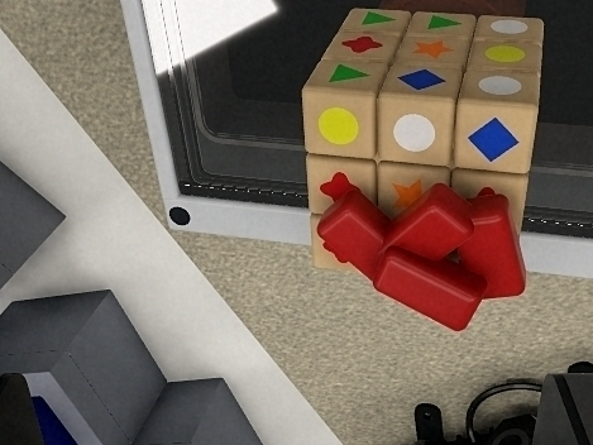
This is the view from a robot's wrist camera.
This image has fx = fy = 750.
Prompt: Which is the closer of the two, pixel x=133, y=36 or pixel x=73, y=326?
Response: pixel x=133, y=36

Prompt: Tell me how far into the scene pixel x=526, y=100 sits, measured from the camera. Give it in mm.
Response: 163 millimetres

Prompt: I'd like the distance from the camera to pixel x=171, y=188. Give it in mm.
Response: 275 millimetres

